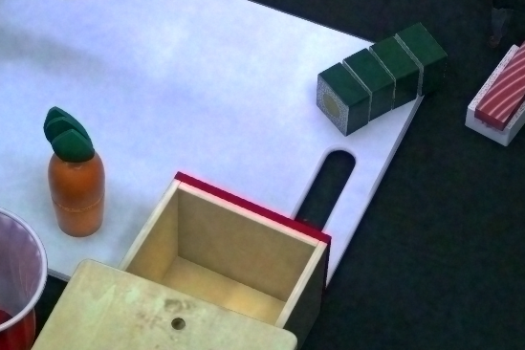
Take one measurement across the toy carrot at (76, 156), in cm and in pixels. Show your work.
Physical span: about 3.3 cm
Endpoints: (50, 159), (99, 154)
Apparent span = sqrt((99 - 50)^2 + (159 - 154)^2) = 49 px
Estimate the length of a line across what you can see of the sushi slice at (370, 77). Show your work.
Physical span: about 5.0 cm
Endpoints: (358, 51), (386, 112)
Apparent span = sqrt((386 - 358)^2 + (112 - 51)^2) = 67 px
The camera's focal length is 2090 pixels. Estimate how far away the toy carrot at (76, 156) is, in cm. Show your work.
Distance from the camera = focal length * physical span / apparent span = 2090 * 3.3 / 49 = 140.8 cm
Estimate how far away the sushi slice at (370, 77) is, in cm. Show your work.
Distance from the camera = focal length * physical span / apparent span = 2090 * 5.0 / 67 = 156.0 cm
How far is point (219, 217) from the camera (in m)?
1.377
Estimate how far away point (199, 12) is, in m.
1.581
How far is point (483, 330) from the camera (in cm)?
142.1
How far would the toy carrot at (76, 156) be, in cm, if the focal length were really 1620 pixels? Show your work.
Distance from the camera = focal length * physical span / apparent span = 1620 * 3.3 / 49 = 109.1 cm
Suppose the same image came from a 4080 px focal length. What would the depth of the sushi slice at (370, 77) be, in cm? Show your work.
Distance from the camera = focal length * physical span / apparent span = 4080 * 5.0 / 67 = 304.5 cm
